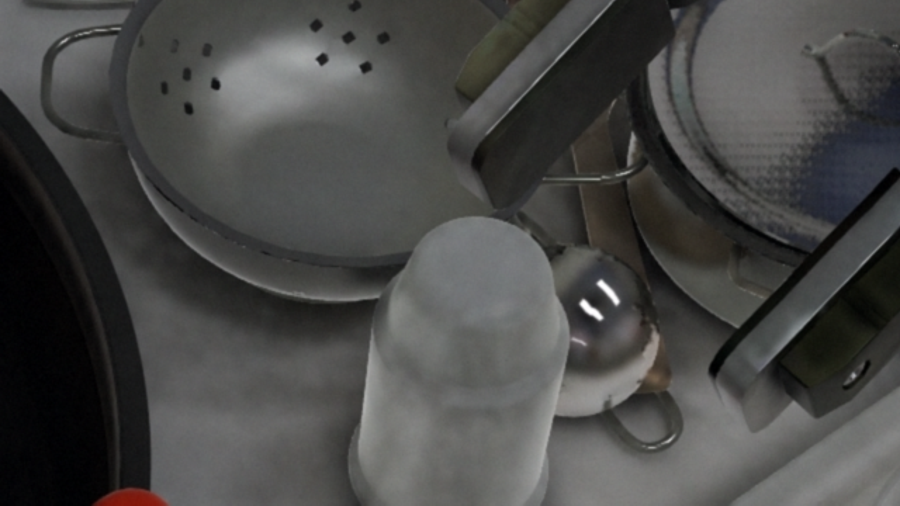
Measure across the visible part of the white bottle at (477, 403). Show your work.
Physical size ≈ 3.9 cm
Endpoints: (365, 385), (553, 415)
Size in pixels = sqrt((553 - 365)^2 + (415 - 385)^2) = 190 px
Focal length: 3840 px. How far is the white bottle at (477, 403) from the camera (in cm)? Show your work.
Distance from the camera = focal length * physical size / size in pixels = 3840 * 3.9 / 190 = 78.8 cm
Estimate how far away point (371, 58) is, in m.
0.867
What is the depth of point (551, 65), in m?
0.526
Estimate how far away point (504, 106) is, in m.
0.525
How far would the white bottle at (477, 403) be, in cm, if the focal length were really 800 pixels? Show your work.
Distance from the camera = focal length * physical size / size in pixels = 800 * 3.9 / 190 = 16.4 cm
